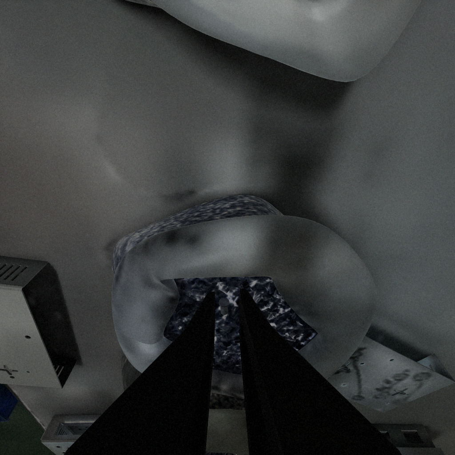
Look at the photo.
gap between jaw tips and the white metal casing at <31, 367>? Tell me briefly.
8.2 inches, roughly.
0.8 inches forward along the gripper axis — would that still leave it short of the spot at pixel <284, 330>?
no
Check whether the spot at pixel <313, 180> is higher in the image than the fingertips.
Yes.
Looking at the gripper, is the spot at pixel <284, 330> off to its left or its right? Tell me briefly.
From what I can see, right.
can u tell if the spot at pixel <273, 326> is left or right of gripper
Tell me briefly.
The spot at pixel <273, 326>? right.
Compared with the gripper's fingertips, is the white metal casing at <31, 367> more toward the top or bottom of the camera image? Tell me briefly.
The white metal casing at <31, 367> is closer to the bottom edge than the gripper's fingertips.
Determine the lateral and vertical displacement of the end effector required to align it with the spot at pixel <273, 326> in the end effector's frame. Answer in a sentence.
Move 1.1 inches right and 1.1 inches down.
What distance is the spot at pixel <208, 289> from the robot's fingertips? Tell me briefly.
0.5 inches from the fingertips.
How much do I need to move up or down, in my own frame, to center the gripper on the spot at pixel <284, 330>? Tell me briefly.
1.3 inches down.
